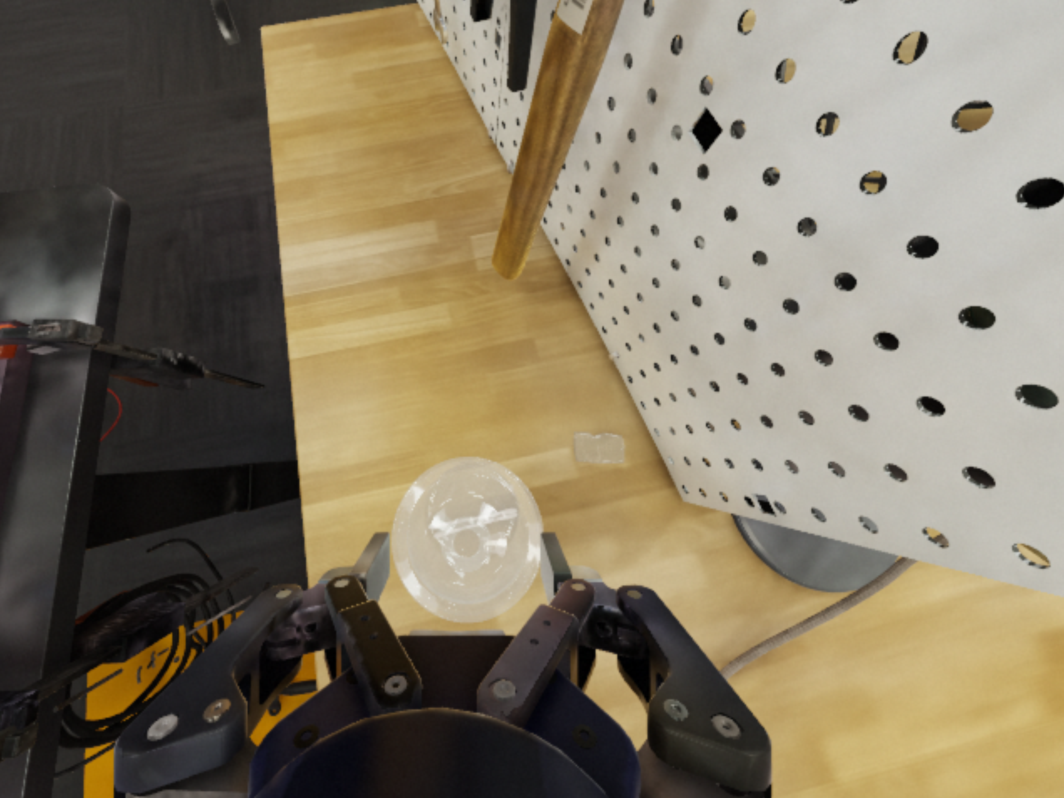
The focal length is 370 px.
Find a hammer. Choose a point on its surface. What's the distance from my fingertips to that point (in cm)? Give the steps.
Where the fingertips would meet: at (466, 548), depth ≈ 18.9 cm
Hammer: at (583, 34), depth ≈ 15.0 cm
Forward = object depth − fingertip depth = 15.0 − 18.9 = -3.9 cm
Right of the fingertips ≈ 4.9 cm
Down from the fingertips ≈ -22.7 cm
Straight-line distance = √(forward² + right² + down²) = √((-3.9)² + 4.9² + (-22.7)²) = 23.5 cm
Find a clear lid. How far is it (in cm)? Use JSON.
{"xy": [444, 554], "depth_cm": 20.7}
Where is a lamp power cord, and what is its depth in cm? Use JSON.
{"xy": [838, 609], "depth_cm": 26.0}
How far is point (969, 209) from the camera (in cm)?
10.5
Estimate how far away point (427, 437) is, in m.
0.341
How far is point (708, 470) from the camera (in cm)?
27.3
